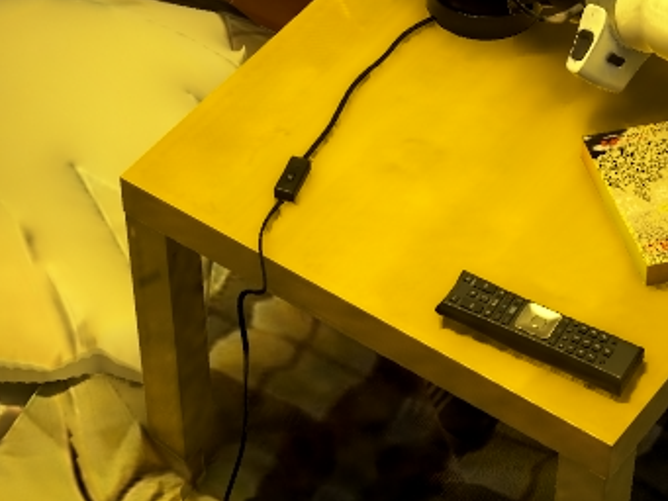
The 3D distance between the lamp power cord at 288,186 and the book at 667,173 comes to 35 cm.
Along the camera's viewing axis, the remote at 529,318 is 223 cm out.
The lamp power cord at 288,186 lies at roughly 236 cm from the camera.
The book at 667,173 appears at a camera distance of 235 cm.
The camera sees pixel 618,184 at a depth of 234 cm.
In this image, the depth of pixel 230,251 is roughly 235 cm.
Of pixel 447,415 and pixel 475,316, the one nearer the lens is pixel 475,316.
